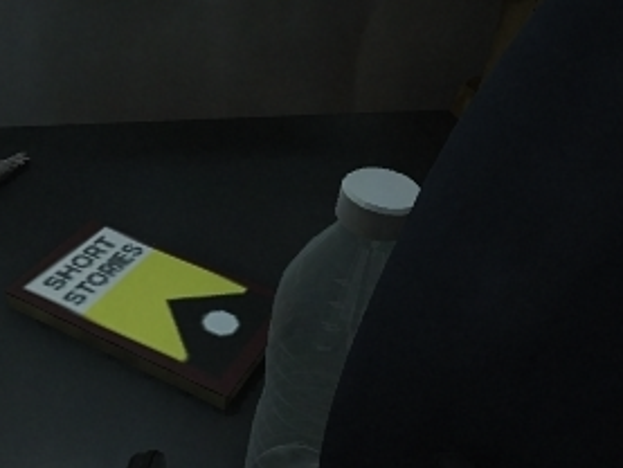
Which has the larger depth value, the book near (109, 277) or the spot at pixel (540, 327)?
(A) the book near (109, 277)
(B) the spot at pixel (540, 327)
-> A
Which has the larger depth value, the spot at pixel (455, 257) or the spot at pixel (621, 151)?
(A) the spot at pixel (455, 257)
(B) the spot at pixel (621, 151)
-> A
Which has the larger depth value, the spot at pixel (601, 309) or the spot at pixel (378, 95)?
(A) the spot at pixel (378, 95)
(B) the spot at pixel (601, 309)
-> A
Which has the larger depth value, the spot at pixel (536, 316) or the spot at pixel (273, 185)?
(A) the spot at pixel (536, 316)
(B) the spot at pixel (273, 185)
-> B
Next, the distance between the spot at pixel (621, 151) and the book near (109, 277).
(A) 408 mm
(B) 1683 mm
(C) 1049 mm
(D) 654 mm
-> A
